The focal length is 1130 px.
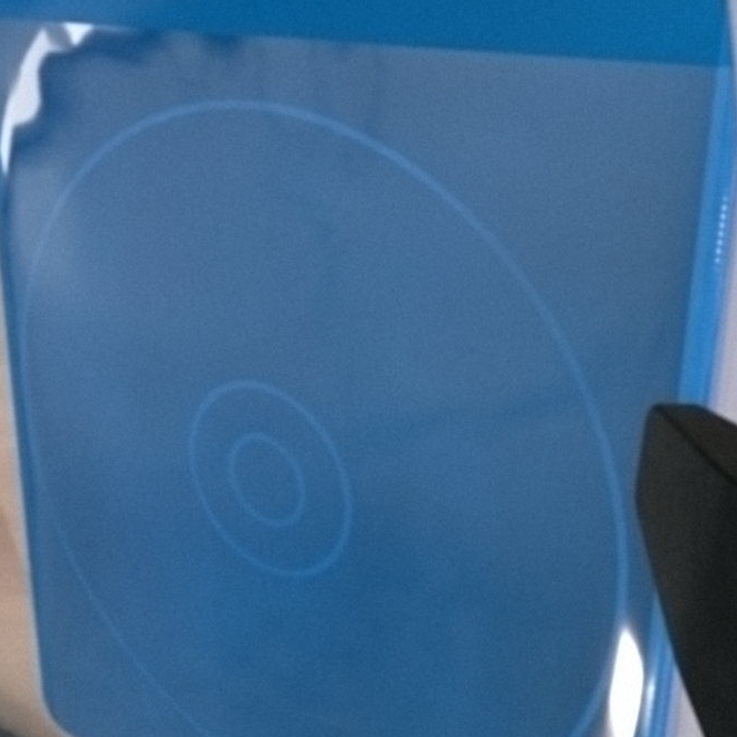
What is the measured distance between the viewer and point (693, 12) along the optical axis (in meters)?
0.125

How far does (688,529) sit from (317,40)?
0.313ft

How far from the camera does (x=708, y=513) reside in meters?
0.079

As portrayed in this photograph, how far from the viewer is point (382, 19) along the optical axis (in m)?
0.147

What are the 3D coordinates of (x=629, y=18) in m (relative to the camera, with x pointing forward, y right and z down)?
(0.129, 0.029, -0.040)

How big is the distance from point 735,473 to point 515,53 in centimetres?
7.7

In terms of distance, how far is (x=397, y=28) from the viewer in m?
0.146

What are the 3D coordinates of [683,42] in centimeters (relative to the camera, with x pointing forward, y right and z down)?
(12.6, 3.5, -3.6)

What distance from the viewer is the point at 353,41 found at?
0.150 meters

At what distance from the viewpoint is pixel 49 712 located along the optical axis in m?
0.247

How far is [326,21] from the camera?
152 mm

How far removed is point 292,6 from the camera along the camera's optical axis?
0.154 meters

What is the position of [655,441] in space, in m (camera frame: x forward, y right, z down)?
(0.090, 0.022, 0.006)

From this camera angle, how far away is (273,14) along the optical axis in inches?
6.16
